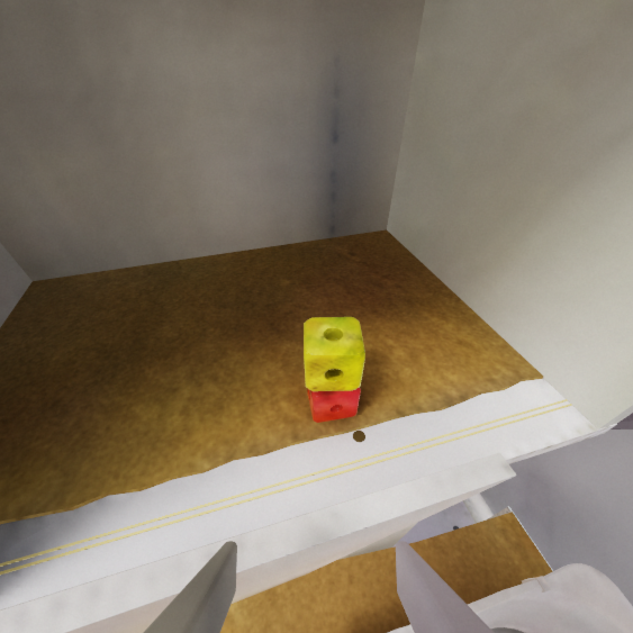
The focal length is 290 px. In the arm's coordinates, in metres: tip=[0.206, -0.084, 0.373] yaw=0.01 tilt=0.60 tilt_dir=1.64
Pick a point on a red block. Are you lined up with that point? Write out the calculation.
Red block: pixel (336, 400)
Spot straight below the gripper: (323, 600)
Offset right in the picture: about 0.014 m
Offset up in the picture: about 0.096 m
Picture right, in the arm's axes = (cos(yaw), sin(yaw)) = (cos(0.01), sin(0.01)) = (1.000, 0.010)
Picture up, in the arm's axes = (-sin(yaw), cos(yaw)) = (-0.010, 1.000)
Move = offset right * picture right + offset up * picture up = 0.014 * (1.000, 0.010) + 0.096 * (-0.010, 1.000) = (0.013, 0.096) m
Goal = tip + move = (0.206, -0.084) + (0.013, 0.096) = (0.219, 0.012) m
Length of the move = sqrt(0.013^2 + 0.096^2) = 0.097 m
Lined up (within 0.02 m)? 0.097 >= 0.02, so no
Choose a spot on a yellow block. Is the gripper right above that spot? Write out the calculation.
Yellow block: pixel (340, 365)
Spot straight below the gripper: (323, 600)
Offset right in the picture: about 0.015 m
Offset up in the picture: about 0.098 m
Picture right, in the arm's axes = (cos(yaw), sin(yaw)) = (cos(0.01), sin(0.01)) = (1.000, 0.010)
Picture up, in the arm's axes = (-sin(yaw), cos(yaw)) = (-0.010, 1.000)
Move = offset right * picture right + offset up * picture up = 0.015 * (1.000, 0.010) + 0.098 * (-0.010, 1.000) = (0.014, 0.098) m
Goal = tip + move = (0.206, -0.084) + (0.014, 0.098) = (0.220, 0.014) m
Length of the move = sqrt(0.014^2 + 0.098^2) = 0.099 m
Lined up (within 0.02 m)? 0.099 >= 0.02, so no
